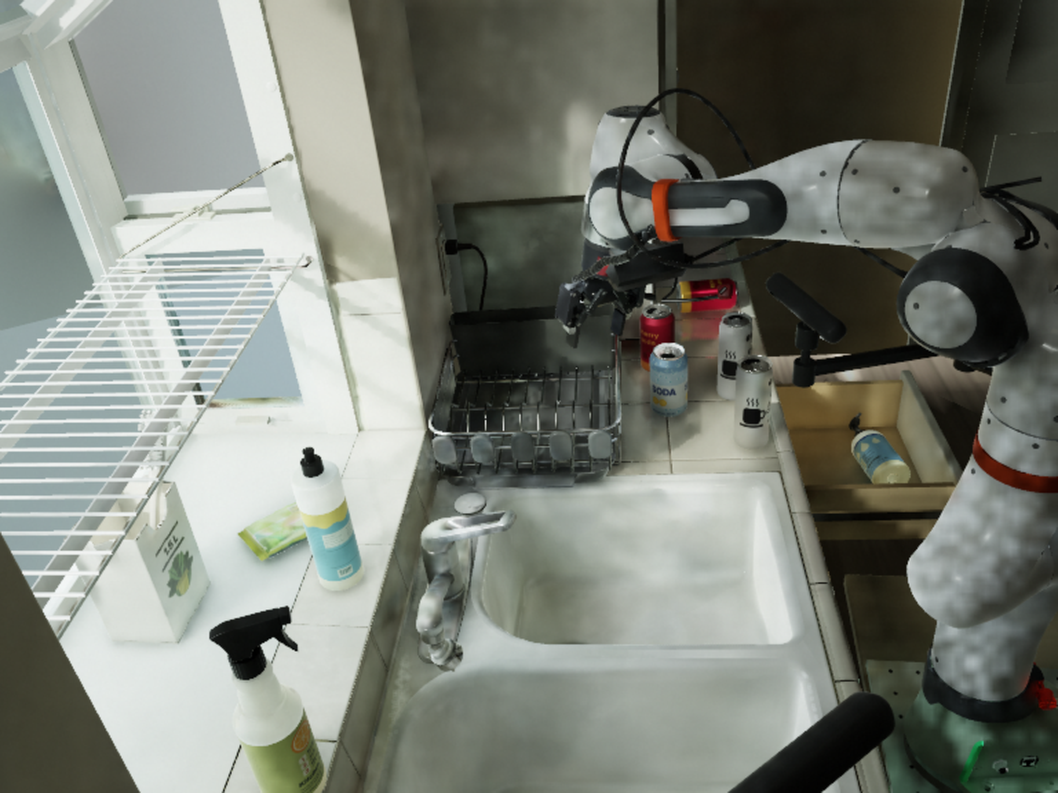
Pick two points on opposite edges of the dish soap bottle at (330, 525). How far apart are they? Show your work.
Real size ≈ 5.8 cm
Edge pixels: (305, 532), (351, 520)
Apparent size = √((351 - 305)² + (532 - 520)²) = 48 px
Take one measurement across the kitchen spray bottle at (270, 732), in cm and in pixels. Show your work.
Real size ≈ 6.6 cm
Edge pixels: (241, 743), (308, 720)
Apparent size = √((308 - 241)² + (743 - 720)²) = 71 px
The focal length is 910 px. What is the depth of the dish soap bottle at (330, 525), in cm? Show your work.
Distance = focal length × real size / apparent size = 910 × 5.8 / 48 = 110.0 cm
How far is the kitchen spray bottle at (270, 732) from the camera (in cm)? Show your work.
Distance = focal length × real size / apparent size = 910 × 6.6 / 71 = 84.6 cm
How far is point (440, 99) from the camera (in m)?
1.520
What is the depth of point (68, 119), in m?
1.249
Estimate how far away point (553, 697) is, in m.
1.210
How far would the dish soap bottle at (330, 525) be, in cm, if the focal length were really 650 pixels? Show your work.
Distance = focal length × real size / apparent size = 650 × 5.8 / 48 = 78.5 cm
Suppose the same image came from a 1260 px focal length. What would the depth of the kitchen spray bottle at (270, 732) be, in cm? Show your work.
Distance = focal length × real size / apparent size = 1260 × 6.6 / 71 = 117.1 cm
